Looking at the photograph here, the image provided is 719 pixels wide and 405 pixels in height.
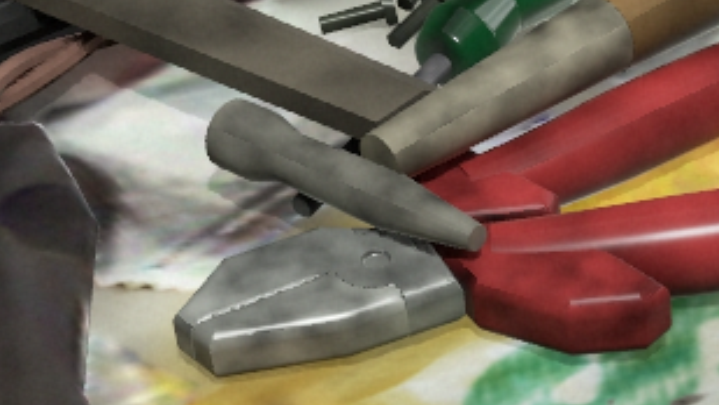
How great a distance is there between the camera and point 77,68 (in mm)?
568

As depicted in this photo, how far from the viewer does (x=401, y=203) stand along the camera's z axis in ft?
1.614

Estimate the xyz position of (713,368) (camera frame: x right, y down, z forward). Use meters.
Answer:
(0.063, 0.029, 0.482)

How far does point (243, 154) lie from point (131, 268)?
3.0 cm

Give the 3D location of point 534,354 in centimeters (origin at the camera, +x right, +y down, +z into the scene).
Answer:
(3.1, 2.7, 48.9)

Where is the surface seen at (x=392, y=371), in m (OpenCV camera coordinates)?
(0.006, 0.030, 0.489)

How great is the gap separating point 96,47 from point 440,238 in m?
0.108

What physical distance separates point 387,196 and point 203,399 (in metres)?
0.049

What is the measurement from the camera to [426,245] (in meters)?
0.497

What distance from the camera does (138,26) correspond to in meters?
0.542

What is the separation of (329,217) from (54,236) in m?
0.052

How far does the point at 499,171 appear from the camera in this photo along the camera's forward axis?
50.8 cm

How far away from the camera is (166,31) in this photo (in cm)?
54.0

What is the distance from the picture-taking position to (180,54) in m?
0.538

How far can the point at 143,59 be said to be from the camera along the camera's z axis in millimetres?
570

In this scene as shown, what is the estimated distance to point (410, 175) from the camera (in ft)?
1.644
